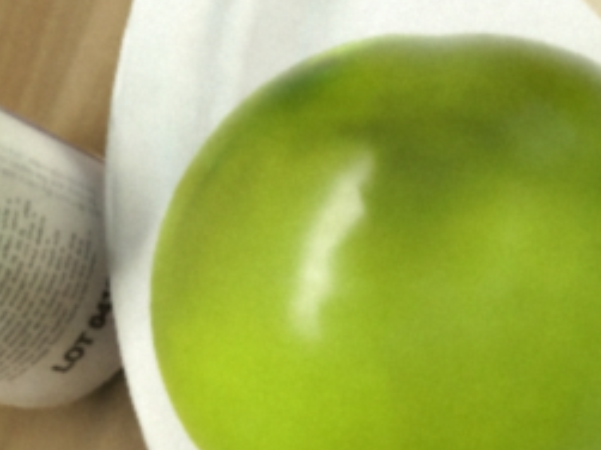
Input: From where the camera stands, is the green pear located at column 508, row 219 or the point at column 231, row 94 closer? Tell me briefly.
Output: The green pear located at column 508, row 219 is closest.
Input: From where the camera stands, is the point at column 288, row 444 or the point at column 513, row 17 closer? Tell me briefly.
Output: The point at column 288, row 444 is closest.
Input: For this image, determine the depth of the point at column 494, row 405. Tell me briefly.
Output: Maybe 3.9 in.
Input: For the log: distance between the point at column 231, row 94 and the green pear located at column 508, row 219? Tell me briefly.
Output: About 3.4 in.
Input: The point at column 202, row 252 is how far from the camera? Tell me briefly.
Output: I'd say 4.2 in.
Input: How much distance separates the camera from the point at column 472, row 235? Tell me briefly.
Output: I'd say 3.8 in.
